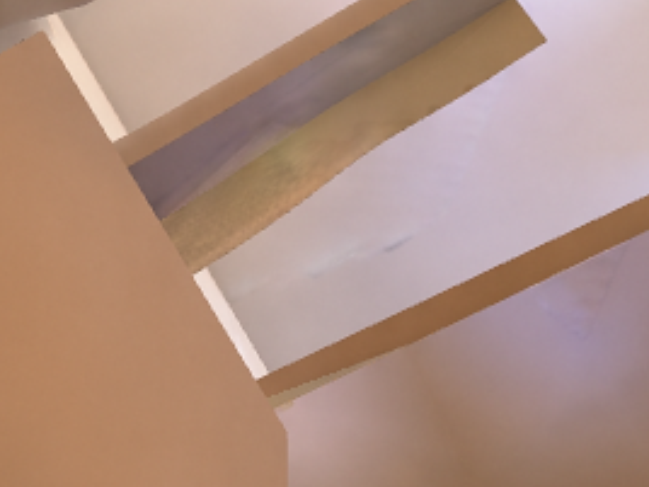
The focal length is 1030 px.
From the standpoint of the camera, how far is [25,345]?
24.9 cm

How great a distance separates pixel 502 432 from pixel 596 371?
0.07 m

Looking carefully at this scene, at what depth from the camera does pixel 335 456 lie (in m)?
0.64

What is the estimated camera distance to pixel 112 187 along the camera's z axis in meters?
0.40

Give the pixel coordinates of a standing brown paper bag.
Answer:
[454,6]

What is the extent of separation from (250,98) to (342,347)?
202 millimetres

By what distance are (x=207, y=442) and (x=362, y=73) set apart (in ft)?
0.89

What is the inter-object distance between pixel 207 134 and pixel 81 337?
27.9 centimetres

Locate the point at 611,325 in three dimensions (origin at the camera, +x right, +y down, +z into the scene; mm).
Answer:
(174, 50, 625)

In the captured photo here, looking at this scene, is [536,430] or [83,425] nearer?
[83,425]

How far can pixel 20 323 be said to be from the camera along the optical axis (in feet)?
0.83

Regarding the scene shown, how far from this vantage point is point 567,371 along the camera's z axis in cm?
63.0

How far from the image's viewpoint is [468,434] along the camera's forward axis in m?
0.64

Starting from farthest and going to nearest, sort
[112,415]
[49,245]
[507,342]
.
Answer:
[507,342] > [49,245] > [112,415]

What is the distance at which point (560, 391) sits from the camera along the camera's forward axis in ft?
2.08

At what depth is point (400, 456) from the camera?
2.095 ft

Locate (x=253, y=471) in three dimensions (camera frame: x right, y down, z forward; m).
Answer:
(-0.028, 0.089, 0.396)

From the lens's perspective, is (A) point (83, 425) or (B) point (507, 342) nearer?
(A) point (83, 425)
